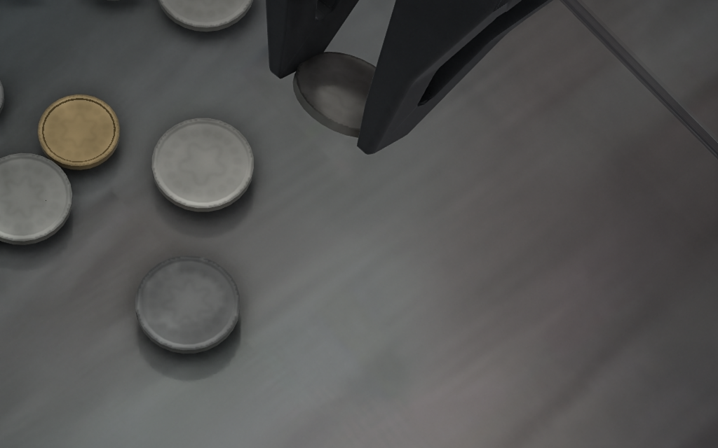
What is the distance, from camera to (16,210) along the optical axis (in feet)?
2.088

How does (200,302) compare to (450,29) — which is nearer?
(450,29)

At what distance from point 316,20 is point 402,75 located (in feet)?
0.128

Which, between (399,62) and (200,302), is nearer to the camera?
(399,62)

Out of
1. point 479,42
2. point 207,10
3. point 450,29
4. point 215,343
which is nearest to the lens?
point 450,29

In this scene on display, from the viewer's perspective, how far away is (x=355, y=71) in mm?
558

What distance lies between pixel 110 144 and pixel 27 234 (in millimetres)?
31

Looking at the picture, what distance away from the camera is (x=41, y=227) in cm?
63.5

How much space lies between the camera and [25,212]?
0.636m

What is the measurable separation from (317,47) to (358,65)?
11 mm

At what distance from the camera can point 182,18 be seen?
0.662 m

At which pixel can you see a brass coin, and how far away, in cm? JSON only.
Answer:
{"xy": [97, 127], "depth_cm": 64.7}

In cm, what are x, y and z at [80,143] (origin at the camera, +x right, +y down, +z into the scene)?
(-6.8, -2.0, 64.5)

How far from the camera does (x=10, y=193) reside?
638 millimetres

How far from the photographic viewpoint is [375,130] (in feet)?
1.747

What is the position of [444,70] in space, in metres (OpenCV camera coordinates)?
(0.017, -0.031, 0.536)

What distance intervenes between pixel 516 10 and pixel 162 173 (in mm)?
142

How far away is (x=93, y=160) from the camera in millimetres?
643
